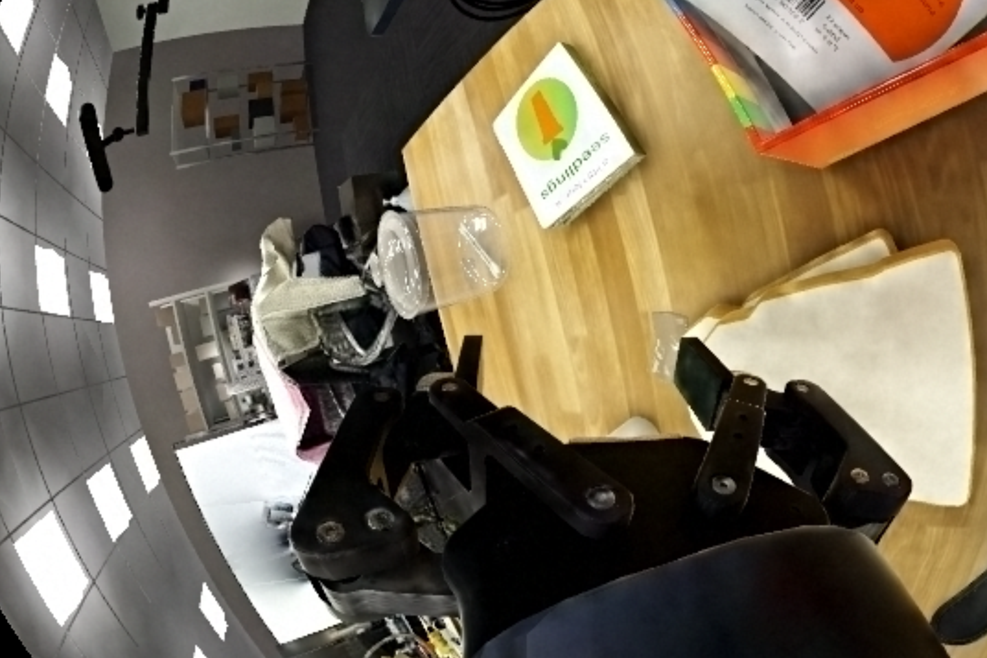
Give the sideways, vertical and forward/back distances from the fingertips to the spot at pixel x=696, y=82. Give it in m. 0.072 metres right, 0.125 metres up, 0.060 metres forward
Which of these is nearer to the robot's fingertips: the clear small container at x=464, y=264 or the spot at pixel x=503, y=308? the clear small container at x=464, y=264
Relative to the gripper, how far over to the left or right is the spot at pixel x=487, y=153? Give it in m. 0.050 metres left
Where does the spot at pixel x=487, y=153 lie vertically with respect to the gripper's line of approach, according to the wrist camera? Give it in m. 0.082 metres up
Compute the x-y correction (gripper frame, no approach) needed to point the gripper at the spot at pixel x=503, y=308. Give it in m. 0.036 metres left, 0.063 metres down
